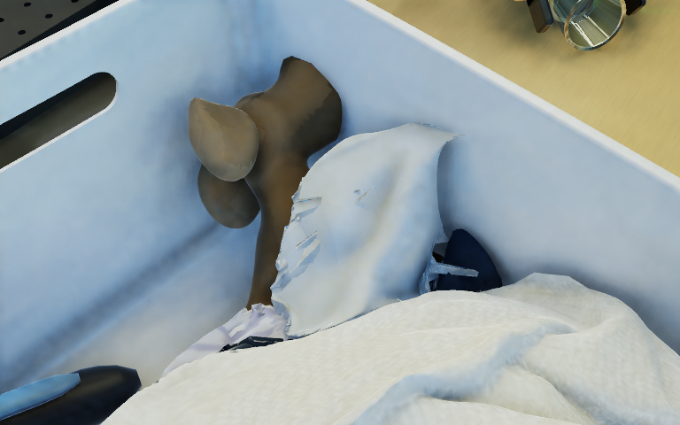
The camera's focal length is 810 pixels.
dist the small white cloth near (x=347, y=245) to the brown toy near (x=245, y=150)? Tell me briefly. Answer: Approximately 7 centimetres.
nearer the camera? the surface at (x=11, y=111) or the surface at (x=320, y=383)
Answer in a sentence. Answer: Pretty sure it's the surface at (x=320, y=383).
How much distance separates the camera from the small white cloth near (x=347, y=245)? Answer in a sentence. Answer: It's roughly 39 centimetres from the lens.
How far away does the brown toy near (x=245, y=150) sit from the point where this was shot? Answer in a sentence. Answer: It's roughly 42 centimetres from the lens.
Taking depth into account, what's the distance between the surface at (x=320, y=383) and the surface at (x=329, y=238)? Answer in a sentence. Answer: That's roughly 11 centimetres.
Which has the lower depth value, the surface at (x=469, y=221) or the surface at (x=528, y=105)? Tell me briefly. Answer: Looks like the surface at (x=528, y=105).
